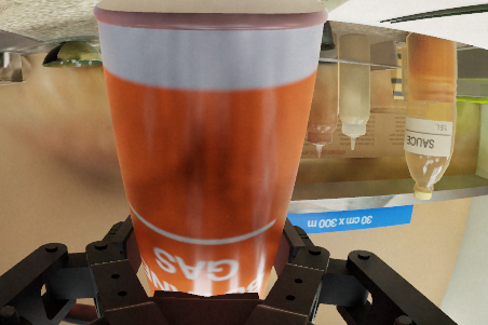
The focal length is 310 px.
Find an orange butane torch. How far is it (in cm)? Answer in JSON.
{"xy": [173, 110], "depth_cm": 6.7}
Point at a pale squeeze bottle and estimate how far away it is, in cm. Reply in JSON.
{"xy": [353, 78], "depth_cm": 54.1}
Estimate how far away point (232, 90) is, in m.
0.063
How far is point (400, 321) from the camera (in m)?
0.063
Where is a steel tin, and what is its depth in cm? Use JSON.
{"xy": [8, 71], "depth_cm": 60.9}
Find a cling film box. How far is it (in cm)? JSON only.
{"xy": [391, 214], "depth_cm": 65.6}
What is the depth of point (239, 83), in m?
0.063
